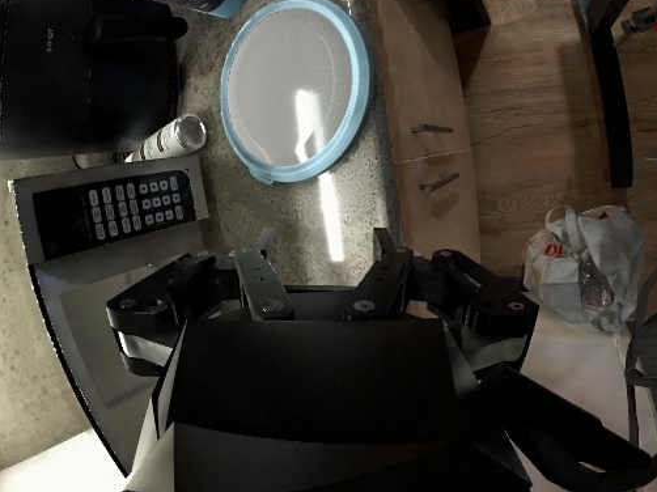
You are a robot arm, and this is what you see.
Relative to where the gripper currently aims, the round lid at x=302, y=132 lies 3 centimeters to the left and 6 centimeters up.
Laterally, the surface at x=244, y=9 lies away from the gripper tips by 12 centimeters to the left.
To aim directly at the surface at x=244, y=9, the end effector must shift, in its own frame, up.
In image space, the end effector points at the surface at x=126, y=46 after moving up.
